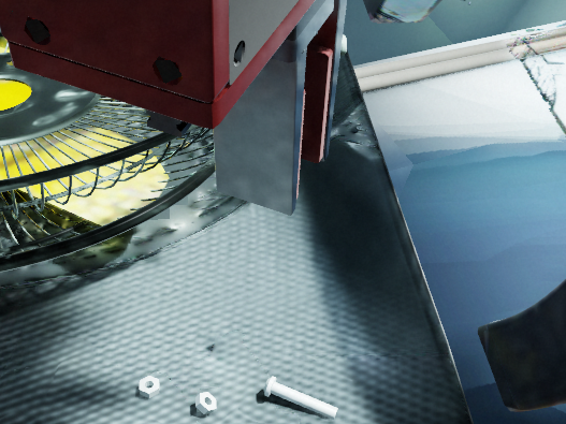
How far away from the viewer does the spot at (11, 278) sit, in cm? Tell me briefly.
It's 38.3 cm away.
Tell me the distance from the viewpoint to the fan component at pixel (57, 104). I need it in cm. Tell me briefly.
About 42.8 cm.
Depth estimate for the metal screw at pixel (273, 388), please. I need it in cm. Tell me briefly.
I'd estimate 33.4 cm.
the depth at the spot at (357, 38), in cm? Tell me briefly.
That's 162.0 cm.
